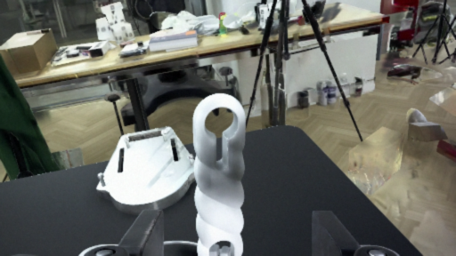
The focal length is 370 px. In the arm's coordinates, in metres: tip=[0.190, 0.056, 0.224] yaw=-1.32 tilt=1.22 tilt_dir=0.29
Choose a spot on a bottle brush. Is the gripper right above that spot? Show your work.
Bottle brush: pixel (212, 201)
Where the gripper would land: below the image
Offset right in the image ≈ -0.009 m
Offset up in the image ≈ 0.010 m
Image right, in the arm's axes = (cos(yaw), sin(yaw)) = (cos(-1.32), sin(-1.32)) = (0.248, -0.969)
Image up, in the arm's axes = (-sin(yaw), cos(yaw)) = (0.969, 0.248)
Move = offset right × image right + offset up × image up = -0.009 × (0.248, -0.969) + 0.010 × (0.969, 0.248) = (0.007, 0.011) m
Goal = tip + move = (0.190, 0.056) + (0.007, 0.011) = (0.197, 0.067) m
Length of the move = √(0.007² + 0.011²) = 0.013 m
Lined up (within 0.02 m)? 0.013 < 0.02, so yes
